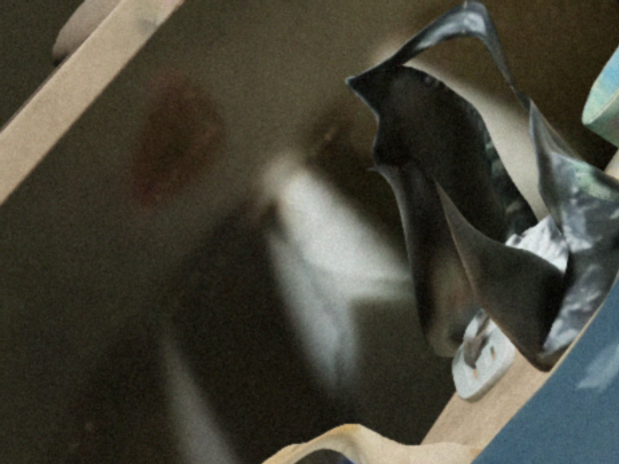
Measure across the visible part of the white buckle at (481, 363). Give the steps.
Actual span ≈ 2.4 cm
Edge pixels: (462, 345), (498, 380)
Span in pixels = √((498 − 462)² + (380 − 345)²) = 50 px
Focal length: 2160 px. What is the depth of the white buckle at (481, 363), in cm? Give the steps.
Distance = focal length × actual span ÷ span in pixels = 2160 × 2.4 ÷ 50 = 103.7 cm
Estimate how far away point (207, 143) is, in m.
1.17
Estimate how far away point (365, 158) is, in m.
1.21
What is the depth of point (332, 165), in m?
1.20
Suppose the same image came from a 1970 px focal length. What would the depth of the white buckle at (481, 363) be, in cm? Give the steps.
Distance = focal length × actual span ÷ span in pixels = 1970 × 2.4 ÷ 50 = 94.6 cm
